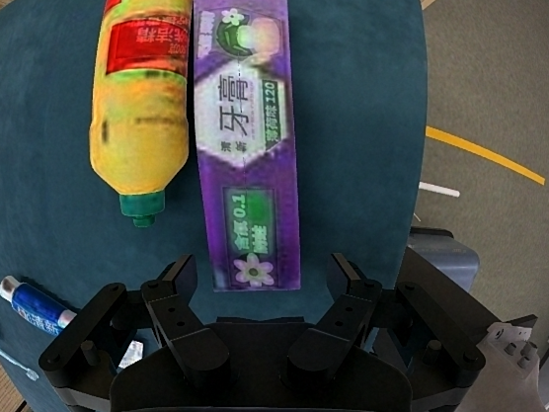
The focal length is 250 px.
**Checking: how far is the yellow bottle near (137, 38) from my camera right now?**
9.5 centimetres

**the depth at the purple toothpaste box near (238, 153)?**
12.7 centimetres

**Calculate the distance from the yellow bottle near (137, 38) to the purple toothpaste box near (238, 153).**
8.4 centimetres

